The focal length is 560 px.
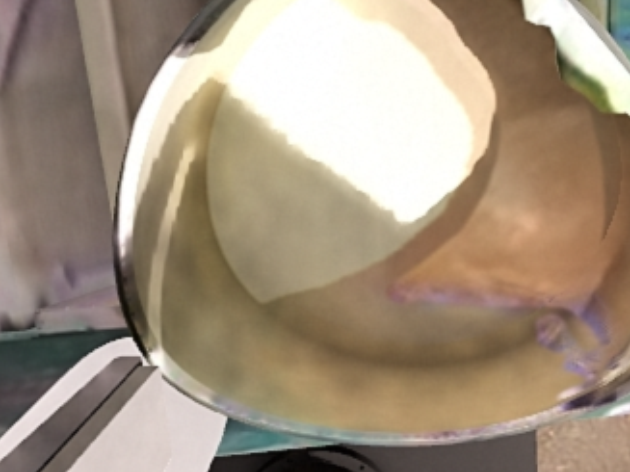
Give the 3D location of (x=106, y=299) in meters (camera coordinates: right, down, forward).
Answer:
(-0.067, 0.019, 0.227)

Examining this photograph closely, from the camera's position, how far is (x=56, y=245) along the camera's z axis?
8.88 inches

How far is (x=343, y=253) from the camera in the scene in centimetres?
18.9

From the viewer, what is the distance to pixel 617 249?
0.576 feet

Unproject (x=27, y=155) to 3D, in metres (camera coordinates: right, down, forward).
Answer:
(-0.090, -0.030, 0.214)

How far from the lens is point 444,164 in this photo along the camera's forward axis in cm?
17.3

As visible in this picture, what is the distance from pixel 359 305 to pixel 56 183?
0.113m

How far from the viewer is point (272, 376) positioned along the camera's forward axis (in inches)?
7.06

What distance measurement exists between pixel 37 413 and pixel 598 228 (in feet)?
0.571

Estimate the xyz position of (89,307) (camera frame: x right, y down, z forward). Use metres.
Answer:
(-0.071, 0.021, 0.224)

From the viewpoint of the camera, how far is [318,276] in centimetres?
19.4

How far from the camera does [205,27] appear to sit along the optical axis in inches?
4.99

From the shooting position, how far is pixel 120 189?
142 millimetres

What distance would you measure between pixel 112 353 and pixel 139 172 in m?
0.085

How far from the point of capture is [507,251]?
0.183m
